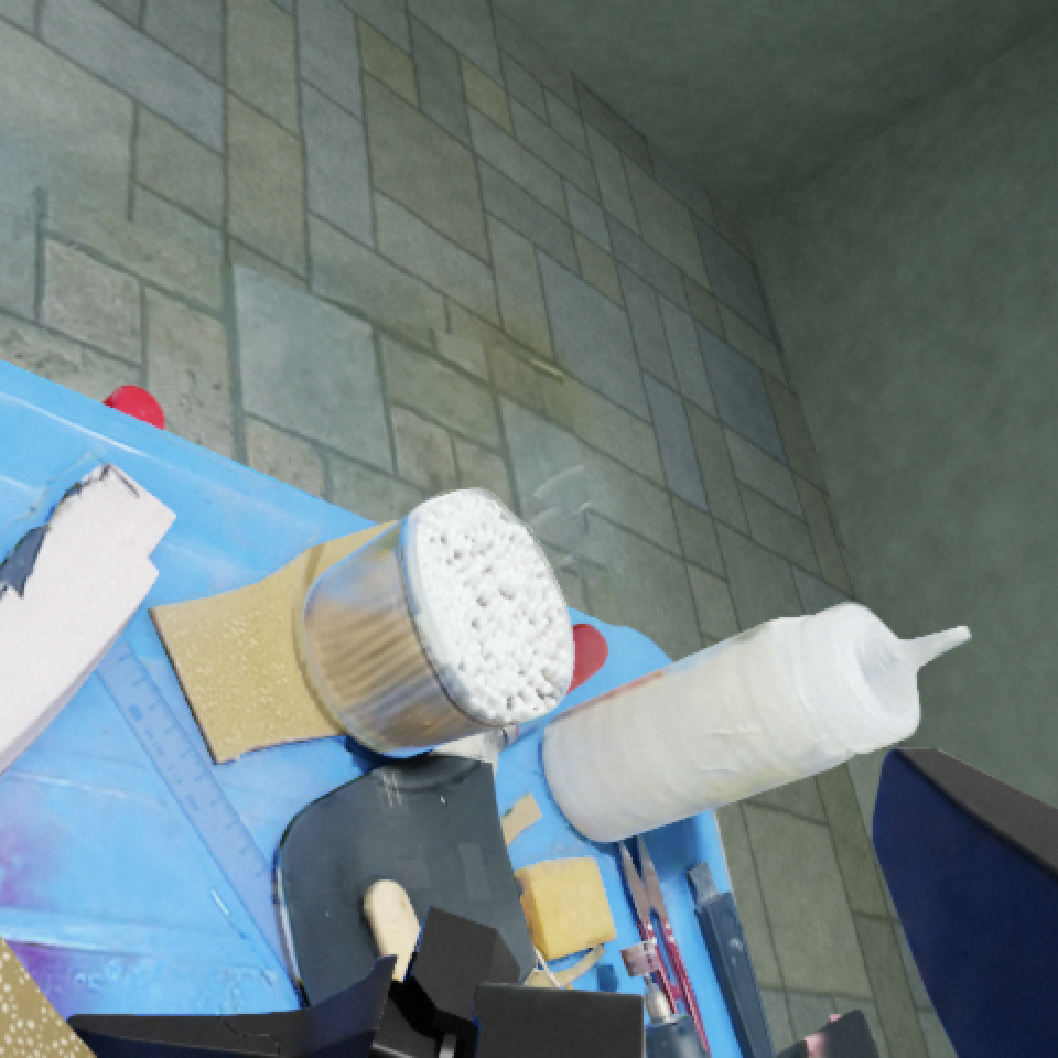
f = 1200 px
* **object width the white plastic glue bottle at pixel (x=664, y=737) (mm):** 66
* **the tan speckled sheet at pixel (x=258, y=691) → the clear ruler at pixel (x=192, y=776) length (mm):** 49
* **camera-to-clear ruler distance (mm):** 418
